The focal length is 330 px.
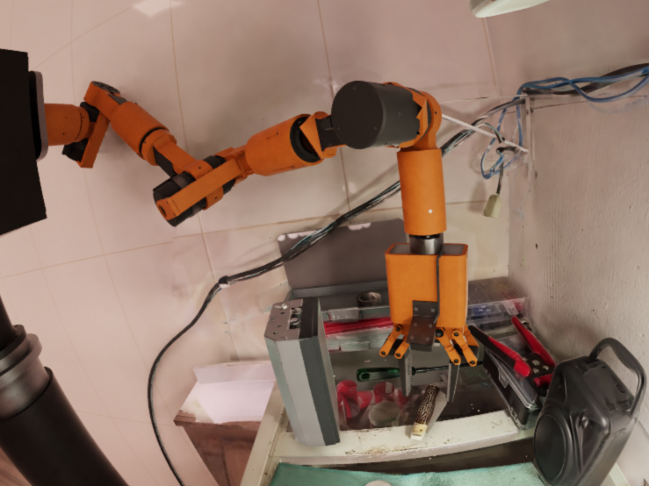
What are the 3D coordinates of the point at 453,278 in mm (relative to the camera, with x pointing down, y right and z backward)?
(34, 126, -306)

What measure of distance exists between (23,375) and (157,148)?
0.392 metres

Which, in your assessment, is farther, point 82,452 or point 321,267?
point 321,267

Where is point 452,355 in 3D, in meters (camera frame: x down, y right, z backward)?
(0.124, 0.142, -0.335)

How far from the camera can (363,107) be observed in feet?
0.758

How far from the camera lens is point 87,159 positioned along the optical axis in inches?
22.07

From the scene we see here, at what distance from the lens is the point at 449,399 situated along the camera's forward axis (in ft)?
1.181

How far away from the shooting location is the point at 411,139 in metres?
0.268

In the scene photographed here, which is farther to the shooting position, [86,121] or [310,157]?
[86,121]

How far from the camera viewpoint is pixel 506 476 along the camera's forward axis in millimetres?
260

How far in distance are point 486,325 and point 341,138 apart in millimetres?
463

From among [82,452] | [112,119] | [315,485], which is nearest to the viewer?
[315,485]

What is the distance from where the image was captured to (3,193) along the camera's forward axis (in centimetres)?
29.3

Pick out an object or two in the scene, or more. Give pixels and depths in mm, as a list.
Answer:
- brown folding knife (430,403): 395 mm
- organizer box (485,296): 556 mm
- black portable speaker (599,405): 193 mm
- red wire stripper (537,387): 306 mm

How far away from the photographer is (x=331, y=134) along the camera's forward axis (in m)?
0.318

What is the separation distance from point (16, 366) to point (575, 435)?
637mm

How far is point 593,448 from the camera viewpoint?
17.6 cm

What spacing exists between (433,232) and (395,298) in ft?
0.278
